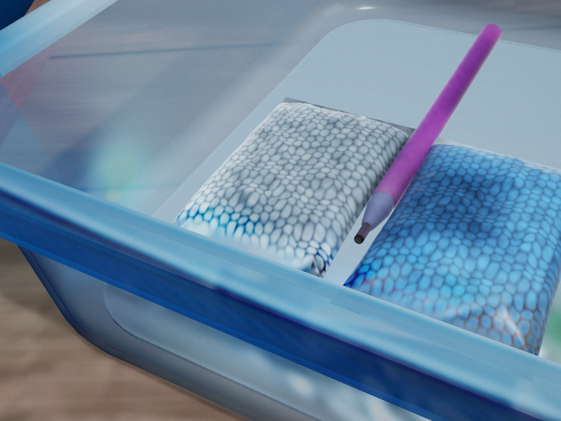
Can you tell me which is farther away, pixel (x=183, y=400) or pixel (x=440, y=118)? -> pixel (x=440, y=118)
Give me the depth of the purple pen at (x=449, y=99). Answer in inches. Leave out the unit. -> 8.0
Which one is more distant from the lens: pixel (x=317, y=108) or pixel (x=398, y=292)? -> pixel (x=317, y=108)
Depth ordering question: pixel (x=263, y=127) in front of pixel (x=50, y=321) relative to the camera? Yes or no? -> No
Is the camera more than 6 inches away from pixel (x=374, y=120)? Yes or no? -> Yes
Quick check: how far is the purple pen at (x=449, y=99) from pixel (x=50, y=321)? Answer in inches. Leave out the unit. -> 5.2
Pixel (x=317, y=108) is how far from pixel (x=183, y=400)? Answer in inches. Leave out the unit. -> 3.8
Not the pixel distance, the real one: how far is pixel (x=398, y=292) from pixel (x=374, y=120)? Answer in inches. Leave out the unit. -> 2.9
